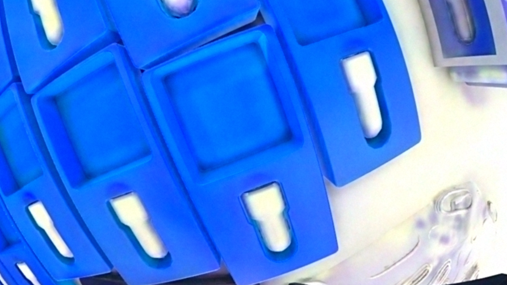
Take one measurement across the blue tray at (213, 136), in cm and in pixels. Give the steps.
True span ≈ 7.9 cm
Edges: (184, 184), (311, 133)
Apparent span = √((311 - 184)² + (184 - 133)²) = 137 px
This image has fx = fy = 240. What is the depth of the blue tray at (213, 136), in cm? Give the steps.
Depth = focal length · true span / apparent span = 240 · 7.9 / 137 = 13.8 cm
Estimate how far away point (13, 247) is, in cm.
16.1
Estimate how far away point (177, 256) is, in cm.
14.6
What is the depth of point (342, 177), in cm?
13.7
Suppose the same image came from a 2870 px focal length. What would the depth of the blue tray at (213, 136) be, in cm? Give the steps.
Depth = focal length · true span / apparent span = 2870 · 7.9 / 137 = 165.5 cm
